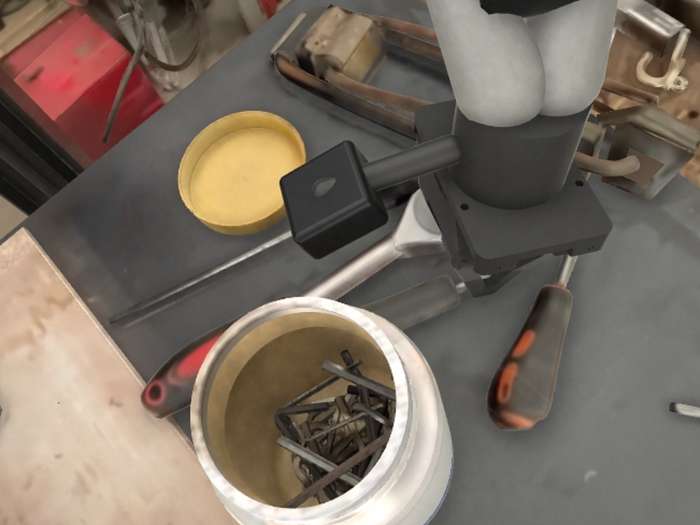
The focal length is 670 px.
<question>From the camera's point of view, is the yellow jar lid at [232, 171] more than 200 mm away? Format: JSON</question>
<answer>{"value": true}</answer>
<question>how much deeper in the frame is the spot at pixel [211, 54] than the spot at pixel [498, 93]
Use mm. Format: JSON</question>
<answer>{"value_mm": 1339}</answer>
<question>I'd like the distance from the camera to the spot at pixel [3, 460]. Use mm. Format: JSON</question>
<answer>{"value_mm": 412}</answer>
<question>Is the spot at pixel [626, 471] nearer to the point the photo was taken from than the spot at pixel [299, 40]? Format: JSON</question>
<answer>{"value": true}</answer>
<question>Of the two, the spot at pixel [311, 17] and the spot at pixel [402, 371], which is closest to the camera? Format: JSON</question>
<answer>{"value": "spot at pixel [402, 371]"}</answer>
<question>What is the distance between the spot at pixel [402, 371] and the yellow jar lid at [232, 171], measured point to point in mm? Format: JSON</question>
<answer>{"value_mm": 273}</answer>
